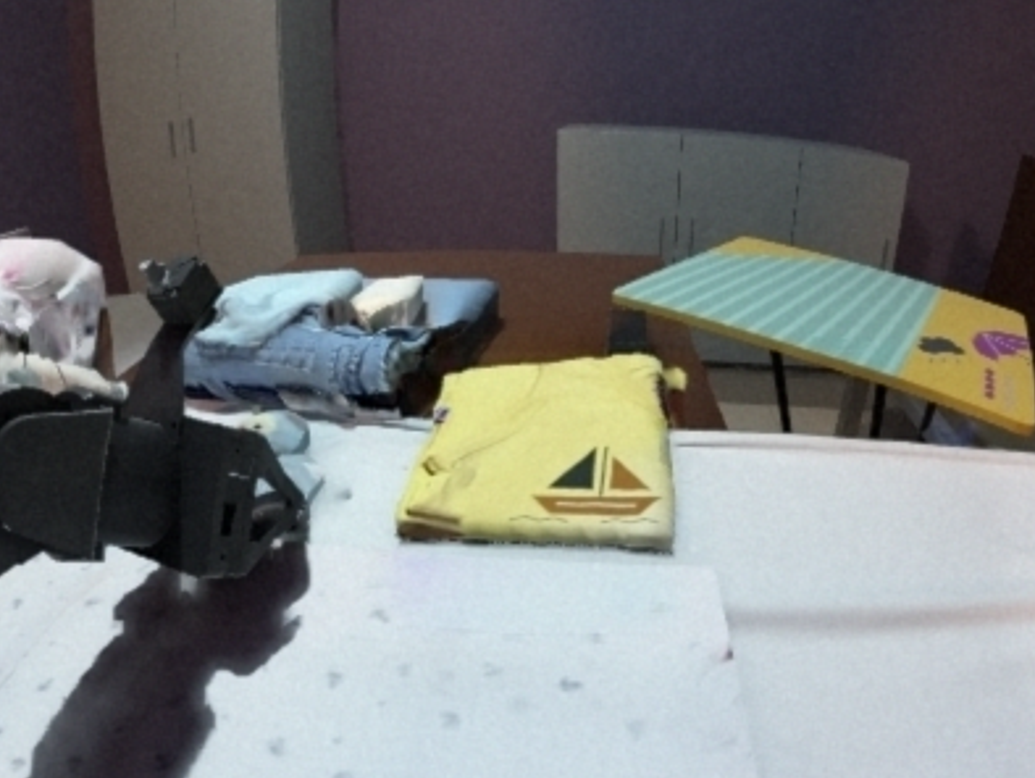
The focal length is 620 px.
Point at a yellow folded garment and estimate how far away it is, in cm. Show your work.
Position in the image: (492, 448)
Edge pixels: (425, 441), (669, 454)
Size in pixels = sqrt((669 - 425)**2 + (454 - 441)**2) = 244 px
Real size ~ 15.0 cm
Distance from the camera = focal length * real size / size in pixels = 620 * 15.0 / 244 = 38.1 cm
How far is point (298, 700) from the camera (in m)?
0.221
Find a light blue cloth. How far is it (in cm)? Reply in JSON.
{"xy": [253, 308], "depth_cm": 41.2}
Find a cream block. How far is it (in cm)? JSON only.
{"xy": [371, 303], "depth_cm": 45.7}
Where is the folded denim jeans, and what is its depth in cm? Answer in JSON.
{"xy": [395, 374], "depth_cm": 41.2}
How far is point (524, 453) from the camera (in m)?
0.364
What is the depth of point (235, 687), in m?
0.221
